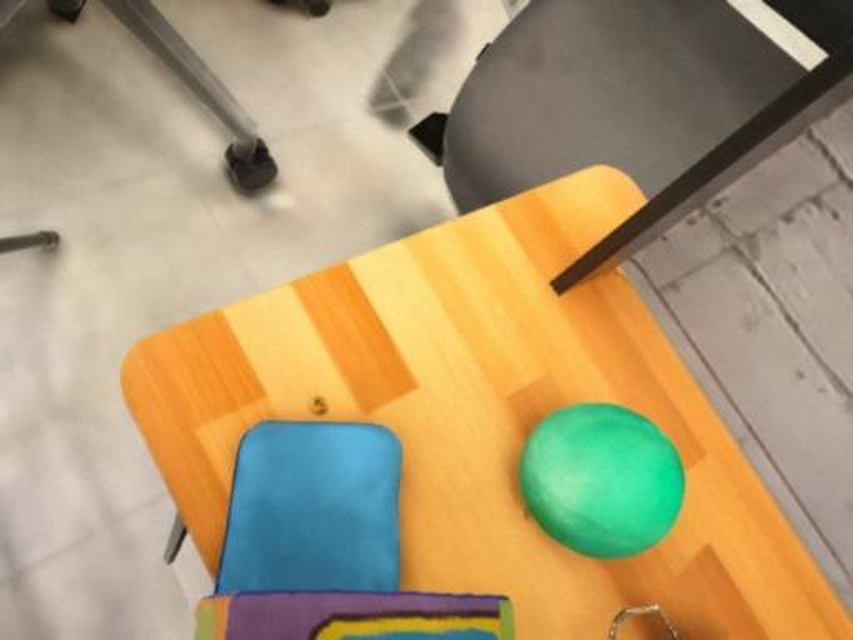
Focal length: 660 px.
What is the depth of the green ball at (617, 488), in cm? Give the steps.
True span ≈ 6.1 cm
Edges: (526, 442), (677, 518)
Span in pixels = √((677 - 526)² + (518 - 442)²) = 169 px
Distance from the camera = focal length · true span / span in pixels = 660 · 6.1 / 169 = 23.8 cm
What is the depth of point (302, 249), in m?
0.949
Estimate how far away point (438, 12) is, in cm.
125.9
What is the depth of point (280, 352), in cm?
26.9
